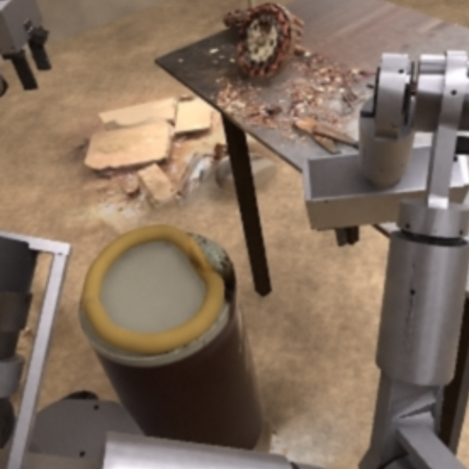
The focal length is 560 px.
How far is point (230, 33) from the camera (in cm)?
141.3
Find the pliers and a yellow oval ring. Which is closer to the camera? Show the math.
Pliers: pixel (322, 131), depth ≈ 98.9 cm
Yellow oval ring: pixel (133, 339), depth ≈ 109.2 cm
Comparison: 98.9 < 109.2
Closer: pliers
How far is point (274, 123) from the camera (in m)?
1.063
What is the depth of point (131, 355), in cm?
111.3
